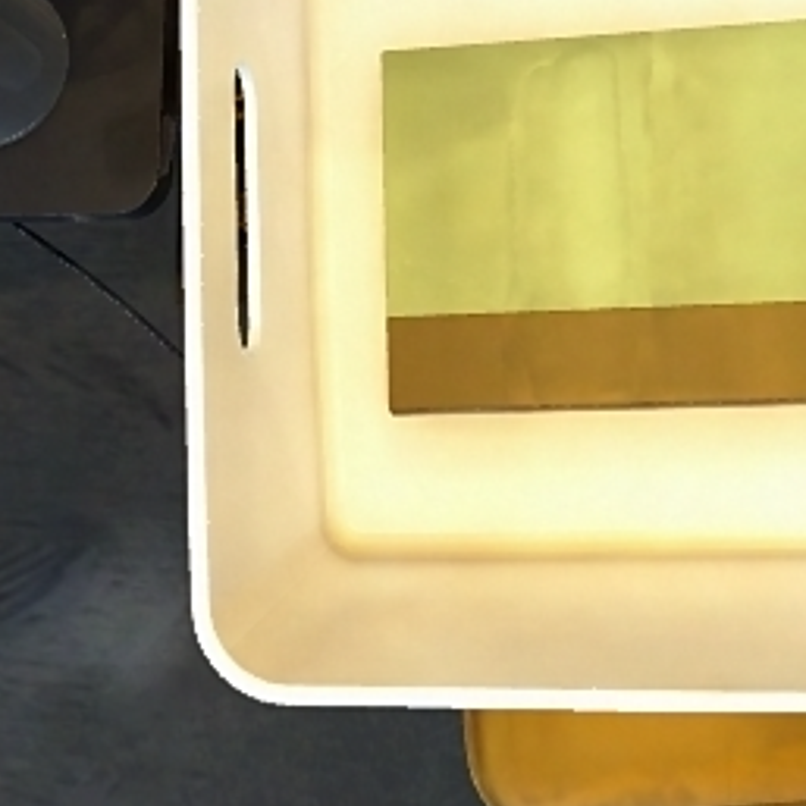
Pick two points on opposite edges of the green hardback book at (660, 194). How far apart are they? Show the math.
Actual span: about 14.7 cm
Edge pixels: (656, 31), (666, 410)
Span in pixels = sqrt((666 - 656)^2 + (410 - 31)^2) = 379 px
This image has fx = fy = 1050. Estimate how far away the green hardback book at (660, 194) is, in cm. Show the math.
Distance = focal length * actual span / span in pixels = 1050 * 14.7 / 379 = 40.7 cm
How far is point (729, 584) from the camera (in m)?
0.374
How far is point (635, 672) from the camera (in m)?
0.293
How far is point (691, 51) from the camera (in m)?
0.408
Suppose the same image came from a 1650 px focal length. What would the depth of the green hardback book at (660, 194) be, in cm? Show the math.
Distance = focal length * actual span / span in pixels = 1650 * 14.7 / 379 = 64.0 cm
